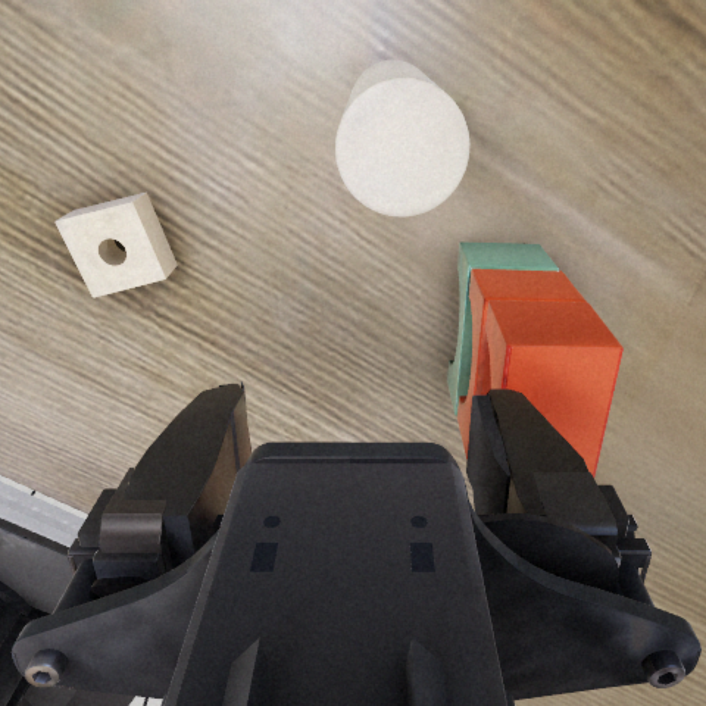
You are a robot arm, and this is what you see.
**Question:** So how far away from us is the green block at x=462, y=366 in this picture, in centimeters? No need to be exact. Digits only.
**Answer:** 23

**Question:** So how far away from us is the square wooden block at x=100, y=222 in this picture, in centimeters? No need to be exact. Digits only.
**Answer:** 22

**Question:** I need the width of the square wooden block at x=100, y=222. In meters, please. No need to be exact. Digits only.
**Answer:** 0.03

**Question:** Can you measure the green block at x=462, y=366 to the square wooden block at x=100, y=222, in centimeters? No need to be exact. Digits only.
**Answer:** 14

